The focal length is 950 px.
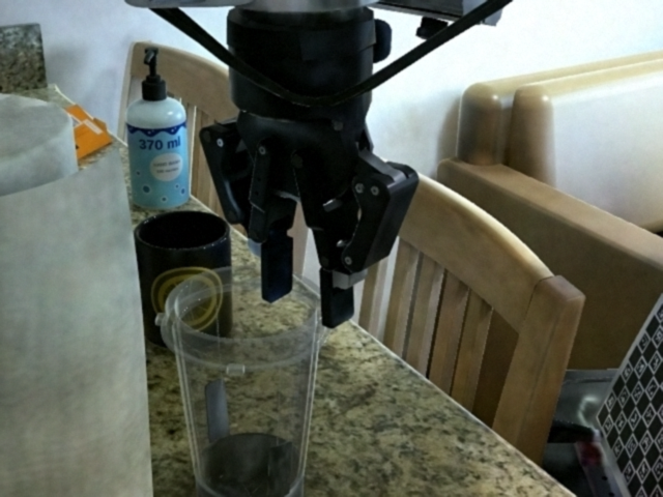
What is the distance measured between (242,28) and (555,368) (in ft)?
1.58

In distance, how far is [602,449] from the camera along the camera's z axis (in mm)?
1035

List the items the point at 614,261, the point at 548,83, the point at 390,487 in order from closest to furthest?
1. the point at 390,487
2. the point at 614,261
3. the point at 548,83

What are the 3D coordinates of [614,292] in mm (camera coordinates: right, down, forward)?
(511, 79, 1710)

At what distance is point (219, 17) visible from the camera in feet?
5.45

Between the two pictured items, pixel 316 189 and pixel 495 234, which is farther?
pixel 495 234

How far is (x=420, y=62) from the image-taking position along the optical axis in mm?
1950

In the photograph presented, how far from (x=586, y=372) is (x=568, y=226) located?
0.60 m

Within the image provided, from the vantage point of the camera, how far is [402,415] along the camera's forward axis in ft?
2.46

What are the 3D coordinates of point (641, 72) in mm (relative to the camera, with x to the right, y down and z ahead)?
(686, -388, 2098)

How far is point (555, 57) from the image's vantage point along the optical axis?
216.3 cm

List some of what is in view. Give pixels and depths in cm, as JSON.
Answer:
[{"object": "wooden chair", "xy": [525, 417], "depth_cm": 82.8}]

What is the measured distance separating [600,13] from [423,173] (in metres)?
0.58

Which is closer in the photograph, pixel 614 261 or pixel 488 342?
pixel 614 261

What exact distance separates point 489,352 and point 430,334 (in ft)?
3.52

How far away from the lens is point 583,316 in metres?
1.79

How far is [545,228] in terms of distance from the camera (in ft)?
5.98

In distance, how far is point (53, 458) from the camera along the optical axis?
1.622 feet
